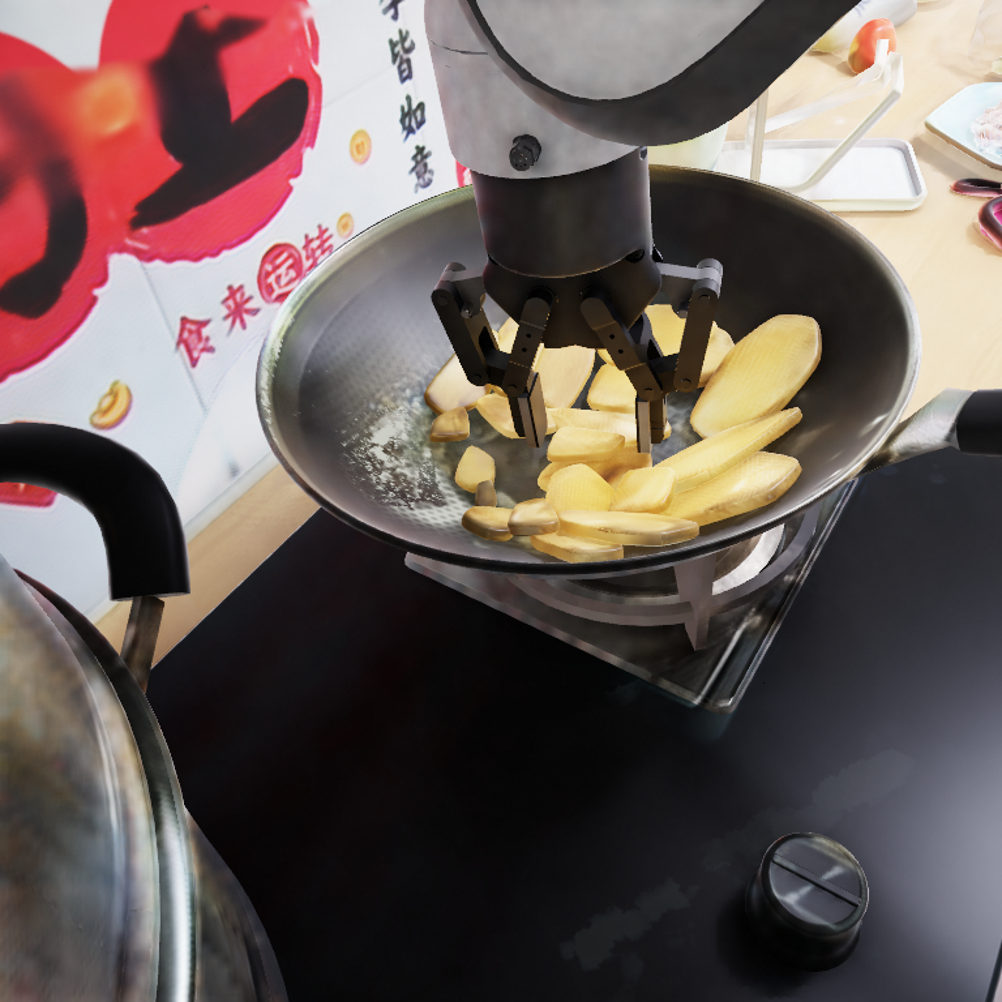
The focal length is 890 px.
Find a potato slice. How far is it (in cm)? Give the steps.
Location: (581, 445)
Opposite edges: (549, 444), (624, 444)
Size in pixels = 624 − 549 = 75 px
Physical size ≈ 4.1 cm
Depth = focal length × physical size ÷ size in pixels = 890 × 4.1 ÷ 75 = 48.7 cm
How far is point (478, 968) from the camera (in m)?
0.370
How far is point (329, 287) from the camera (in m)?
0.504
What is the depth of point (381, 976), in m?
0.372
